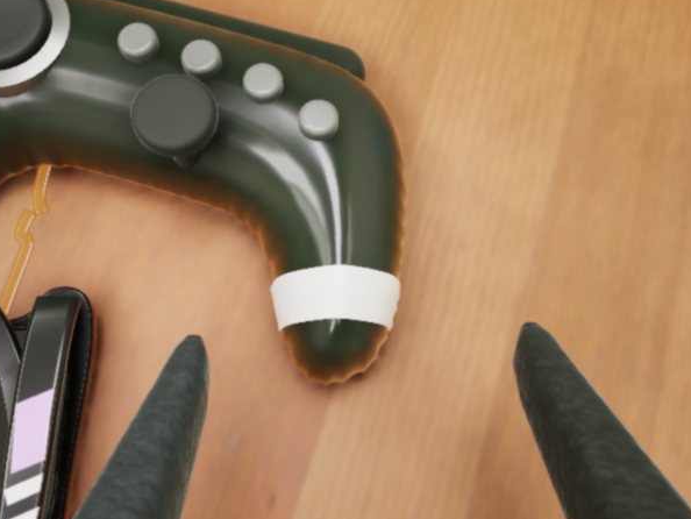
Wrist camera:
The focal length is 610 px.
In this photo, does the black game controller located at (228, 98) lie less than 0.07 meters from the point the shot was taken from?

No.

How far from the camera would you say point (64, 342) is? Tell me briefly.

The range from the camera to point (64, 342) is 0.16 meters.

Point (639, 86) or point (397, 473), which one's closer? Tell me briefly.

From the camera's viewpoint, the closer of point (397, 473) and point (639, 86) is point (397, 473).

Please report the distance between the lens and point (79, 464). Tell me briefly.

Point (79, 464) has a depth from the camera of 0.17 meters.

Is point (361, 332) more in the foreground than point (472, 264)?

Yes.

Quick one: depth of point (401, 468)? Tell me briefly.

The estimated depth of point (401, 468) from the camera is 0.17 meters.

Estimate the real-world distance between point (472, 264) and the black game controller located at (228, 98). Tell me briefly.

As the crow flies, point (472, 264) to the black game controller located at (228, 98) is 0.09 meters.

